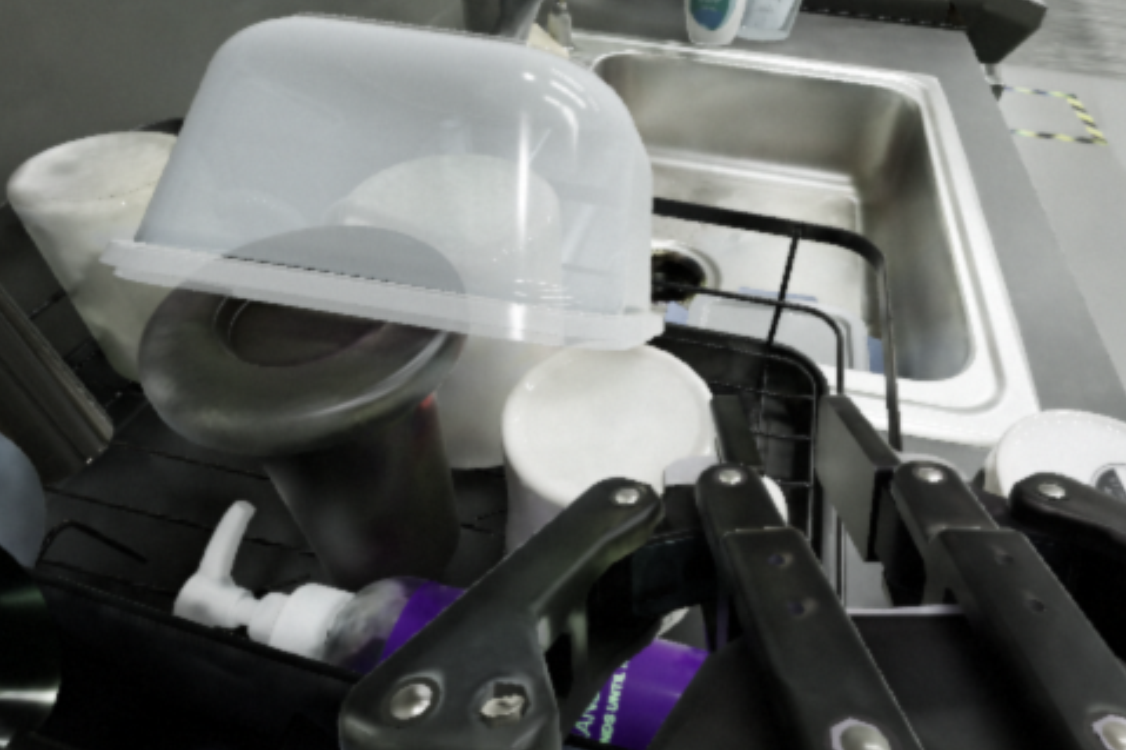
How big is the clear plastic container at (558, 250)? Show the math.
Real size ~ 15.1 cm
Edges: (176, 136), (650, 211)
Apparent size = sqrt((650 - 176)**2 + (211 - 136)**2) = 480 px
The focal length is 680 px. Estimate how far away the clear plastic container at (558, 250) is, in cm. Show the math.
Distance = focal length * real size / apparent size = 680 * 15.1 / 480 = 21.4 cm
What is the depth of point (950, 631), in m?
0.087
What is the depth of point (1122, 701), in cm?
6.8
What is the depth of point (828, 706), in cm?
6.8
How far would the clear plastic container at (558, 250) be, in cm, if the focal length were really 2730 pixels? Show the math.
Distance = focal length * real size / apparent size = 2730 * 15.1 / 480 = 85.9 cm
